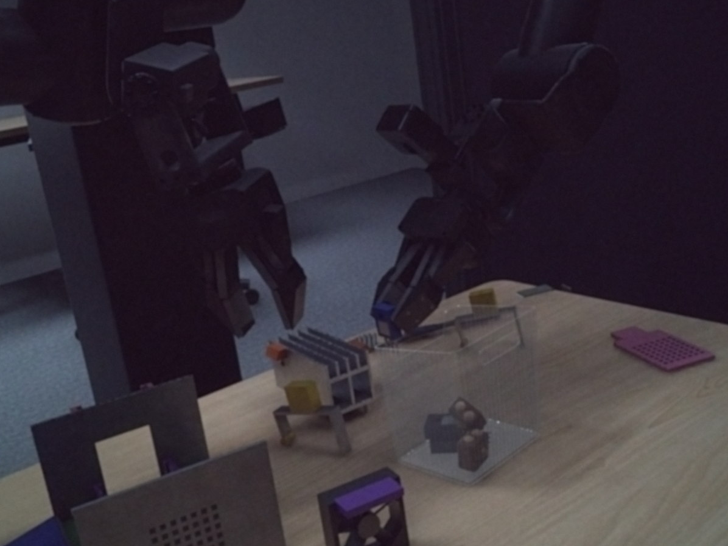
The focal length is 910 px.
### Quick check: how far is the clip at (308, 395) from the blue transistor at (389, 327) (centimetres)?
12.9 cm

### Farther one, the surface at (309, 362) or the fan at (353, 496)?
the surface at (309, 362)

### How far does the camera sit from the blue transistor at (389, 327) (centimetres)?
87.9 cm

### please estimate depth for the clear plastic container at (486, 355)
(Unit: centimetres)
79.6 cm

